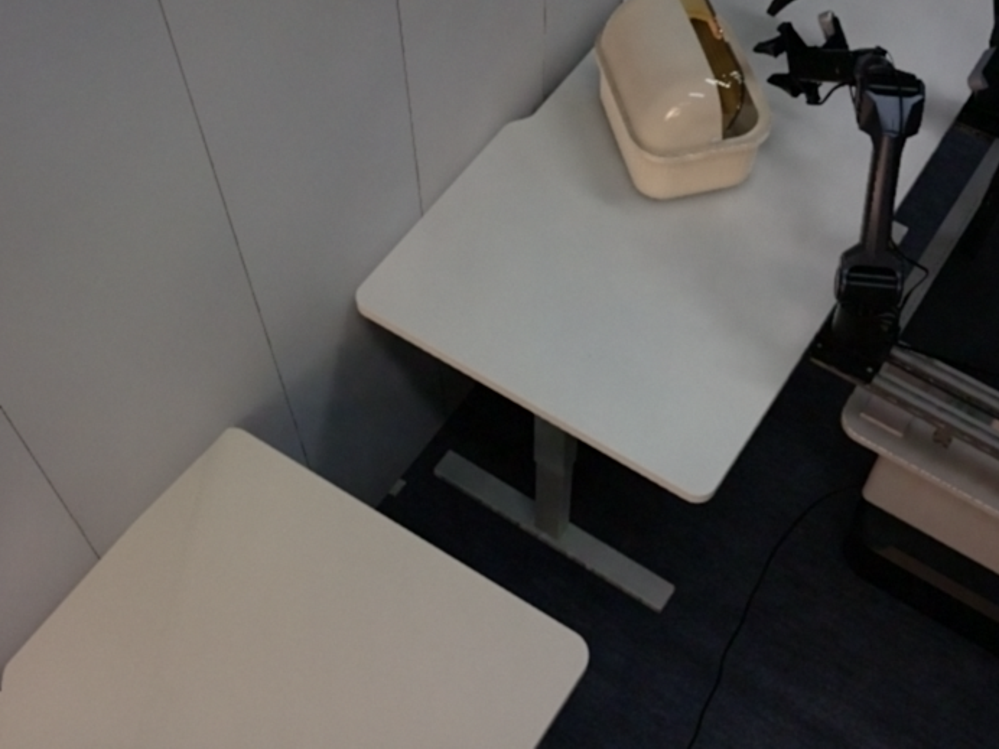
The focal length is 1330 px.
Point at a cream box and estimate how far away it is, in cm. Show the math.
Position in the image: (705, 134)
Endpoints: (609, 119), (749, 63)
Size in pixels = √((749 - 609)² + (119 - 63)²) = 151 px
True size ≈ 27.3 cm
Depth = focal length × true size / size in pixels = 1330 × 27.3 / 151 = 240.5 cm
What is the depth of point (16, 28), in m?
1.34
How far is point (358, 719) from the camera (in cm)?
187.5
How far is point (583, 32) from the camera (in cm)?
262.9
